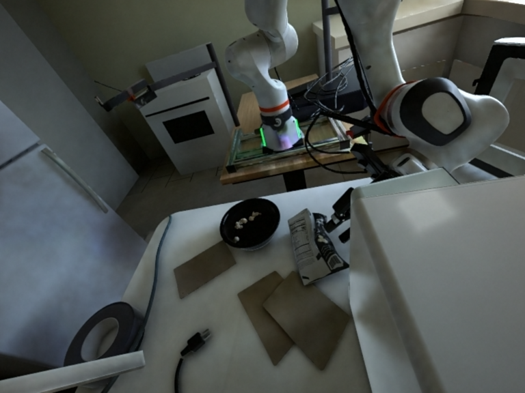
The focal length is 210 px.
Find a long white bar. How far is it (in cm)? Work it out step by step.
Location: (27, 384)
Opposite edges: (70, 365), (74, 386)
Apparent span = sqrt((74 - 70)**2 + (386 - 365)**2) = 21 px
Physical span ~ 2.8 cm
Distance from the camera = focal length * physical span / apparent span = 210 * 2.8 / 21 = 28.0 cm
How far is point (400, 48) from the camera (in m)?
1.381
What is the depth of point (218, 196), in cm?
209.6
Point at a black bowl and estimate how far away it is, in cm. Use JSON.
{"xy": [256, 228], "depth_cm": 65.0}
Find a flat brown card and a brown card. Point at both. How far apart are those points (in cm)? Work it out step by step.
Flat brown card: at (326, 327), depth ~ 41.6 cm
Brown card: at (184, 279), depth ~ 58.5 cm
Difference across the image ~ 33.6 cm
Depth difference = 58.5 - 41.6 = 16.9 cm
Distance = sqrt(difference across the image**2 + depth difference**2) = sqrt(33.6**2 + 16.9**2) = 37.6 cm
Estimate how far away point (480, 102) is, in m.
0.346
